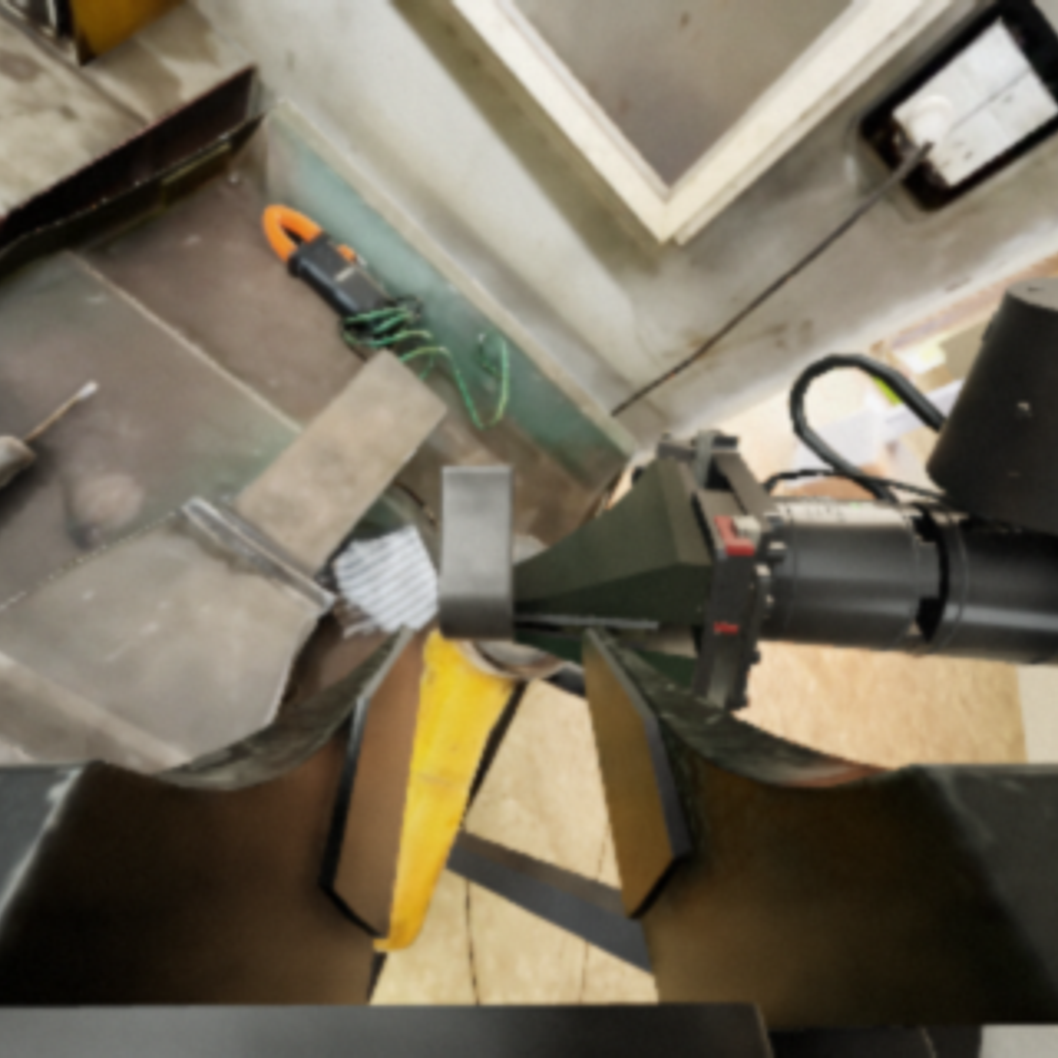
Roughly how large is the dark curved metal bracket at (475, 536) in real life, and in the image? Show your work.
Real span ≈ 5.2 cm
Endpoints: (473, 641), (477, 466)
Span in the image = √((477 - 473)² + (641 - 466)²) = 175 px
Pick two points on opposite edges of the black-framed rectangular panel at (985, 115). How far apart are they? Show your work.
Real span ≈ 11.2 cm
Endpoints: (926, 49), (1021, 155)
Span in the image = √((1021 - 926)² + (155 - 49)²) = 142 px
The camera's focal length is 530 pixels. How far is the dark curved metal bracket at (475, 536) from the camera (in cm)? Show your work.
Depth = focal length × real span / span in the image = 530 × 5.2 / 175 = 15.7 cm
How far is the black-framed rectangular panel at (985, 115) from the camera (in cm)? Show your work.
Depth = focal length × real span / span in the image = 530 × 11.2 / 142 = 41.8 cm
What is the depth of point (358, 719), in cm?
9.2
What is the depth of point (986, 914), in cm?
2.9
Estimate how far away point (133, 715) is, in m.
0.203
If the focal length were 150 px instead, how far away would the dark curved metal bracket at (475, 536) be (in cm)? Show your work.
Depth = focal length × real span / span in the image = 150 × 5.2 / 175 = 4.5 cm
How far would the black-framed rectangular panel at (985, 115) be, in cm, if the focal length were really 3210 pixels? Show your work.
Depth = focal length × real span / span in the image = 3210 × 11.2 / 142 = 253.2 cm
